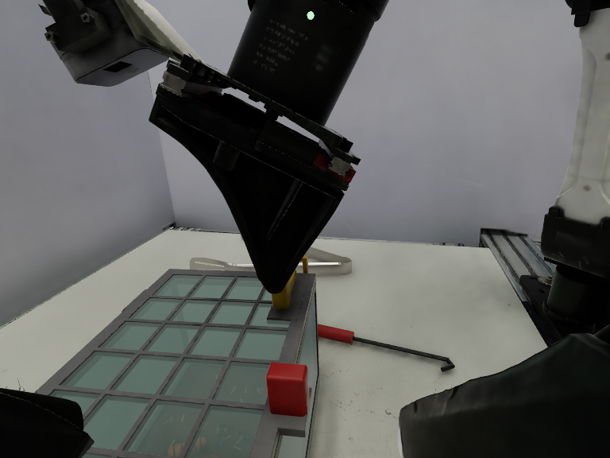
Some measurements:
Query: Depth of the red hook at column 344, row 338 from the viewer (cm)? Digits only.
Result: 40.4
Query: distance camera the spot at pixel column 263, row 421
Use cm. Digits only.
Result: 16.8
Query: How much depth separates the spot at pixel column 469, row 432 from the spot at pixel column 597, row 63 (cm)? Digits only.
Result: 24.0
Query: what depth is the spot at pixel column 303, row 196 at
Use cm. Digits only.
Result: 19.1
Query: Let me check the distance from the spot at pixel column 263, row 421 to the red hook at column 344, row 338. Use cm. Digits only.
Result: 24.8
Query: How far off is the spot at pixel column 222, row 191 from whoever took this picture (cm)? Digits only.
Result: 17.5
